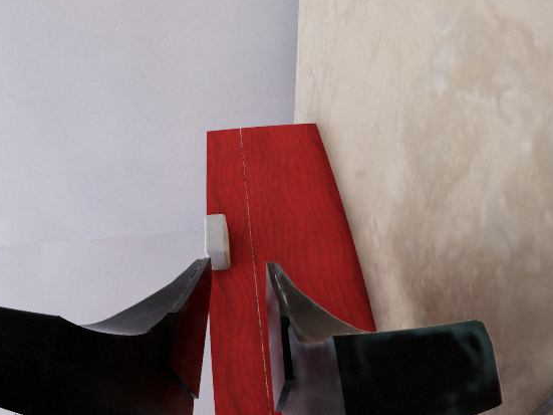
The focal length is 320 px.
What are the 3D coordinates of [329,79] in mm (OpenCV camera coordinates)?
(38, -90, 212)

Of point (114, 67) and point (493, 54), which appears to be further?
point (114, 67)

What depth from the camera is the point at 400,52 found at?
0.369ft

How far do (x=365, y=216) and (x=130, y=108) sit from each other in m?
0.33

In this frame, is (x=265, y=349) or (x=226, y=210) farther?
(x=226, y=210)

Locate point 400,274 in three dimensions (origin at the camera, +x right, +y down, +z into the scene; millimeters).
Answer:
(57, 30, 136)

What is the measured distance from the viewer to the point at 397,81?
0.12 meters

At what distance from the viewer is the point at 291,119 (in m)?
0.42

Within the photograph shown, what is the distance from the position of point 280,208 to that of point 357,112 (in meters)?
0.08

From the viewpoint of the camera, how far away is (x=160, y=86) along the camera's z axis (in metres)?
0.36

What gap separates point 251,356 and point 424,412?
144mm

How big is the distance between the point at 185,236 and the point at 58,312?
0.914 feet

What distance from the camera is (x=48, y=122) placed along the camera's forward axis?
353 millimetres

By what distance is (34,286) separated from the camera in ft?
1.58

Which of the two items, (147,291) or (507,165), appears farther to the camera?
(147,291)

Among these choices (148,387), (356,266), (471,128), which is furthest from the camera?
(356,266)

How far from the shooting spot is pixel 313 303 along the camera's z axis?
9.2cm

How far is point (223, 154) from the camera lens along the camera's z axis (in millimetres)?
240

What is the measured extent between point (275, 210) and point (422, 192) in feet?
0.37

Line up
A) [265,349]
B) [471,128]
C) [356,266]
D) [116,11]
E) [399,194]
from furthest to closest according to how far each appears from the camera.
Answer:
1. [116,11]
2. [356,266]
3. [265,349]
4. [399,194]
5. [471,128]

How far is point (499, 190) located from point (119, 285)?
0.56 m

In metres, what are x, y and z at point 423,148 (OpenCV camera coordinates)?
(0.055, -0.022, 0.110)

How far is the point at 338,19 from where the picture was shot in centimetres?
17.3
